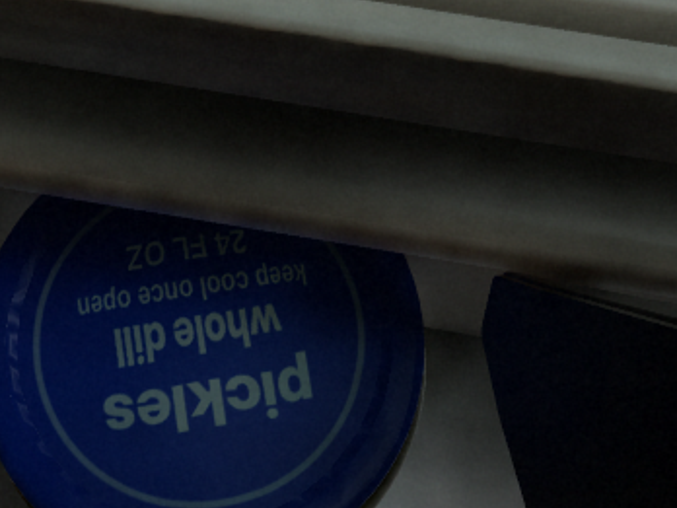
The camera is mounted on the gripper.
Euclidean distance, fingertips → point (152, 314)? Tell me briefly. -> About 1.8 cm from point (152, 314).
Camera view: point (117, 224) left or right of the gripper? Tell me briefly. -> left
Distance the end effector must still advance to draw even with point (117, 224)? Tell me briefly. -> 2.1 cm in the pointing direction.
